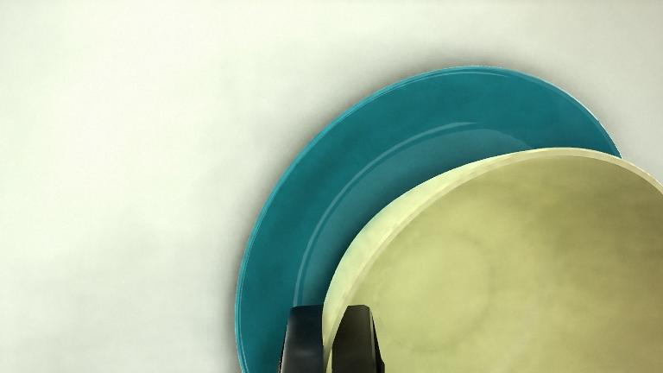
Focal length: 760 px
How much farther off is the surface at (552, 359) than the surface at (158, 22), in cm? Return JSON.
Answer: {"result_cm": 3}
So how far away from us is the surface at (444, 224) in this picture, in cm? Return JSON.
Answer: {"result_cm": 17}
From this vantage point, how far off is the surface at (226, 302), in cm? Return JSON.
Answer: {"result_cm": 16}
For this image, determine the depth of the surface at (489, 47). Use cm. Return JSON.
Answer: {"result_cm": 17}
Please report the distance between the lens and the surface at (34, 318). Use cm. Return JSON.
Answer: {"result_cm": 15}
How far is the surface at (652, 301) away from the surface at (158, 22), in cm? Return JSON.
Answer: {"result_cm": 11}
